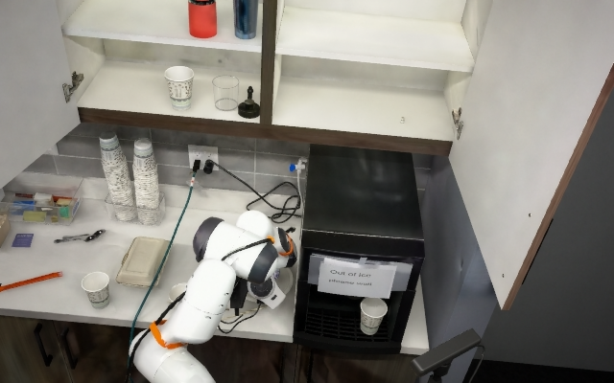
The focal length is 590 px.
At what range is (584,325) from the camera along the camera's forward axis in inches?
110.26

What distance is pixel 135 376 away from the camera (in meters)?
2.25

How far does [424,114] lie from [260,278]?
32.93 inches

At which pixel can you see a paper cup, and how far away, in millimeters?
(100, 287), 2038 millimeters

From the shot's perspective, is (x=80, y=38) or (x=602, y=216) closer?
(x=80, y=38)

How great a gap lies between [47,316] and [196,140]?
2.671ft

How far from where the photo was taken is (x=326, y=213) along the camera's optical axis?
1.82 meters

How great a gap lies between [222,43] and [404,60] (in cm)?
51.1

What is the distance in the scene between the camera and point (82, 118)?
181.4 centimetres

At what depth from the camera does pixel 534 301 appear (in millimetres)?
2714

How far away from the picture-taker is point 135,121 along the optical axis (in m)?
1.81

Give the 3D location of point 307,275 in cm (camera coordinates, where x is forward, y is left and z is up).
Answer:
(178.7, -0.1, -25.6)

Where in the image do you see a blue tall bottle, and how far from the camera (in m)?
(247,10), 1.599 m

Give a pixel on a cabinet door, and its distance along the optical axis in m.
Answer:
[550, 48], 1.182 m

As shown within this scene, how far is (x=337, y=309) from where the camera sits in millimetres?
2051

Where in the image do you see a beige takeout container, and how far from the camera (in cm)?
(138, 271), 207.2 cm

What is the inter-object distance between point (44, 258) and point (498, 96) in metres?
1.70

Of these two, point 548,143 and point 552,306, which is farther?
point 552,306

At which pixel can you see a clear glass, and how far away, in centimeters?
[224, 86], 185.4 centimeters

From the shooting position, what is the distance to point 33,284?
2.08 meters

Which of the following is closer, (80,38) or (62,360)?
(80,38)

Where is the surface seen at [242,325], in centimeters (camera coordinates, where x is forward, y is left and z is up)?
(201.3, 22.2, -45.9)
